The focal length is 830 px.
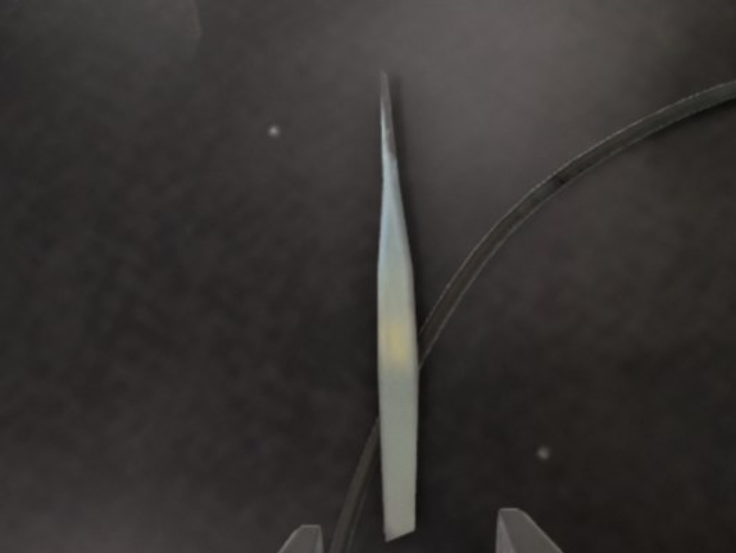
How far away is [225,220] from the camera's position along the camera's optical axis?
0.189 meters

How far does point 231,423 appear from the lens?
18.0 centimetres

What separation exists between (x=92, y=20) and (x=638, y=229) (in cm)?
13.7

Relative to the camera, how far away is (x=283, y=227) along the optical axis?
0.188 m

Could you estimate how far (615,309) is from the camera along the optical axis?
18.3 cm

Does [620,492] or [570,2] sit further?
[570,2]

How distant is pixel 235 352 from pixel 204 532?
38 mm

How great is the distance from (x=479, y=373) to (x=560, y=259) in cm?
3.1

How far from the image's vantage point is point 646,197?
18.8cm

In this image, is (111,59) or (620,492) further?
(111,59)

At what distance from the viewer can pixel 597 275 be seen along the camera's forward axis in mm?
184

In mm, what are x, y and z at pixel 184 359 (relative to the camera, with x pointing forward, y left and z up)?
(183, 40, -18)

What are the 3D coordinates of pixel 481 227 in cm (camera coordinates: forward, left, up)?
(18.7, -2.6, 1.1)

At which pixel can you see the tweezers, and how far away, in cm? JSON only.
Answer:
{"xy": [390, 292], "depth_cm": 17.9}

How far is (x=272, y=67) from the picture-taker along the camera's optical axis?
0.196 m

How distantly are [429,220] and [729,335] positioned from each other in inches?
2.77

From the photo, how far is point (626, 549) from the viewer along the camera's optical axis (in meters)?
0.173
